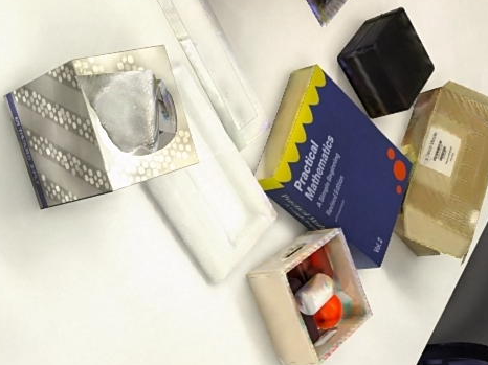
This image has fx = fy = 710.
How wide is the gray tissue box at pixel (129, 111) where the fingers would close on it (centimeters)? Reply in plain English. -> The real-world width of the gray tissue box at pixel (129, 111) is close to 11.5 centimetres.
how big is the gray tissue box at pixel (129, 111) lengthwise
(Unit: centimeters) Reply in plain English. -> At full length, the gray tissue box at pixel (129, 111) measures close to 16.4 centimetres.
At what distance from the camera does the small wooden box at pixel (286, 331) appear (centimeters)? Reply in plain English. -> The depth of the small wooden box at pixel (286, 331) is 87.8 centimetres.
dist the gray tissue box at pixel (129, 111) to the small wooden box at pixel (286, 331) (centimeters)? Reply in plain English. -> Between the gray tissue box at pixel (129, 111) and the small wooden box at pixel (286, 331), the distance is 38.3 centimetres.
